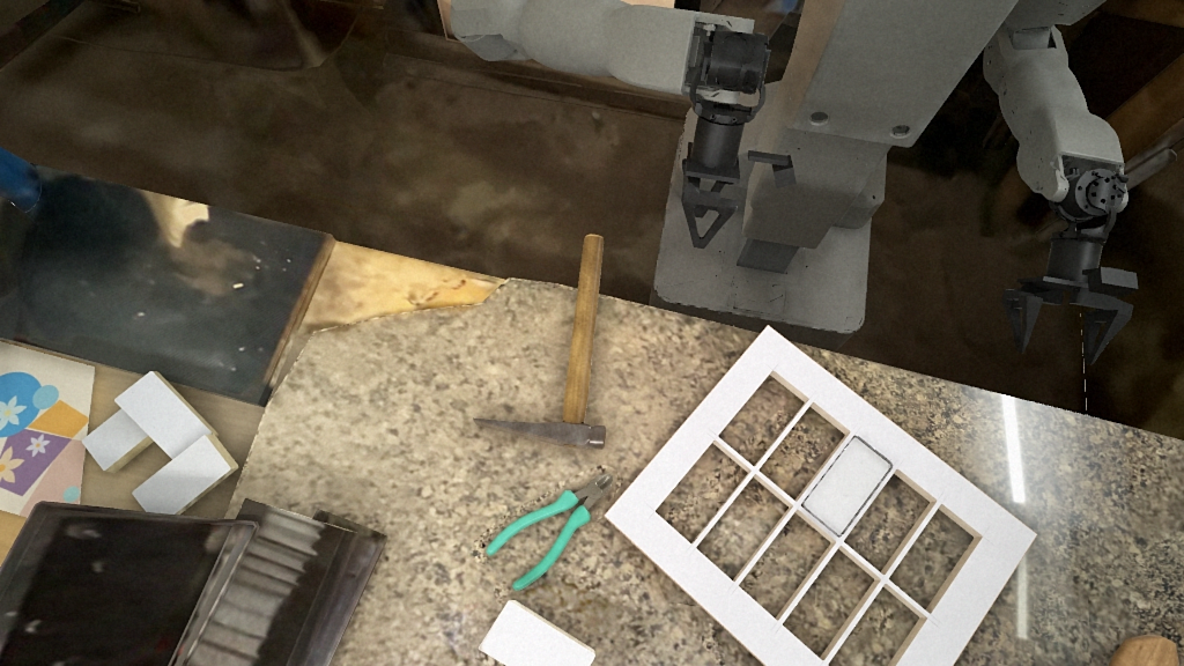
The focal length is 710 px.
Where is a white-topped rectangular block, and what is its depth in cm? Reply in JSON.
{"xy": [184, 482], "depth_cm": 78.4}
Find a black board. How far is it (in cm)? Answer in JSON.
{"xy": [132, 273], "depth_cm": 88.2}
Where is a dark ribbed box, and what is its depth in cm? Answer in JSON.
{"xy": [260, 613], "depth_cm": 69.1}
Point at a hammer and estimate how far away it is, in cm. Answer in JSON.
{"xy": [577, 399], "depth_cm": 80.8}
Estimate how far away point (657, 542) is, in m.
0.759
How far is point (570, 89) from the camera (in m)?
2.124
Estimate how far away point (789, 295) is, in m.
1.675
